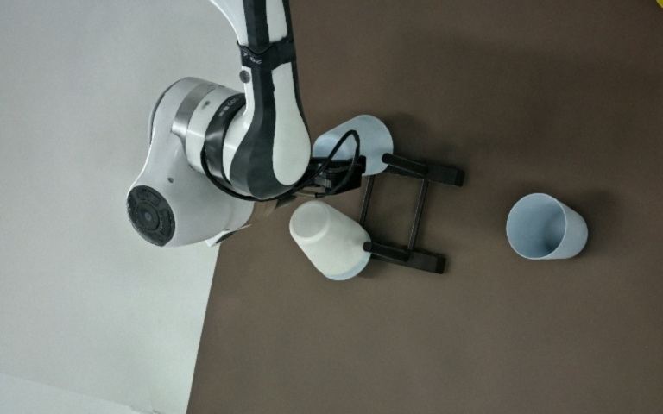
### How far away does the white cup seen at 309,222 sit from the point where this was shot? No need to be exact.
2.1 metres.

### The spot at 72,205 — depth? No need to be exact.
2.4 metres.

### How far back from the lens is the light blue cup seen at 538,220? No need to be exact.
2.0 metres.

